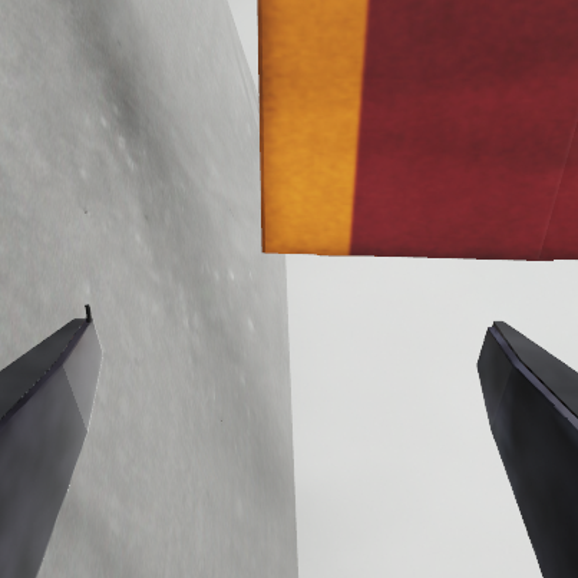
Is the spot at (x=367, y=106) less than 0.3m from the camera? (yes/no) Yes
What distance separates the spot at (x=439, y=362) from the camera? About 0.80m
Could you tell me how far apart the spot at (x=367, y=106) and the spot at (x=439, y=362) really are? About 0.69m
